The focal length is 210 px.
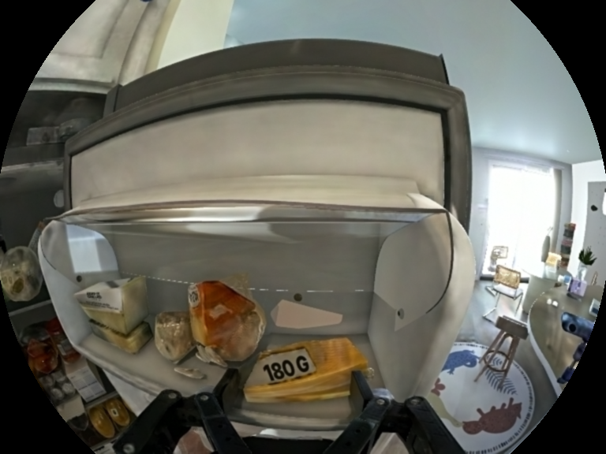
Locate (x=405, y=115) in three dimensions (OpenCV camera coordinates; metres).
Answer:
(0.080, -0.087, 0.136)

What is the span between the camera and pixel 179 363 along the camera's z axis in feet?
0.48

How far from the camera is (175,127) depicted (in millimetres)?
143

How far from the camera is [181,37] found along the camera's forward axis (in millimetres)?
264

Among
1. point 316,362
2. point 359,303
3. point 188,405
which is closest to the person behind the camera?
point 188,405

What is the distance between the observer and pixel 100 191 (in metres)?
0.15

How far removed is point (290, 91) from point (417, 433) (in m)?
0.22

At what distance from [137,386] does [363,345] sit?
8.86 inches

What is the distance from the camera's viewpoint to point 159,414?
0.06 meters

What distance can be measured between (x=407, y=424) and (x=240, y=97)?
0.24 meters

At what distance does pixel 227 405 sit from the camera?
94 mm

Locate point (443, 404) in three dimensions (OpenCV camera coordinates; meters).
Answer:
(1.161, 1.467, 1.022)

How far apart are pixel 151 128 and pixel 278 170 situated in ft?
0.42

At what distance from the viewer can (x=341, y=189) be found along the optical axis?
139 mm

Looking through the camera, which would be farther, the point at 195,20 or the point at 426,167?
the point at 195,20

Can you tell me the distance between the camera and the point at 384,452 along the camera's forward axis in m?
0.76

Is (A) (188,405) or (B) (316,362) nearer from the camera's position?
(A) (188,405)

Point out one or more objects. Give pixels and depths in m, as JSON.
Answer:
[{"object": "yellow cheese package", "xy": [273, 384], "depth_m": 0.119}, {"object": "orange cheese wedge", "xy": [242, 315], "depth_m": 0.161}, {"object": "small wrapped cheese", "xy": [174, 330], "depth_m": 0.157}, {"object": "stool", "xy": [512, 329], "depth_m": 0.942}]
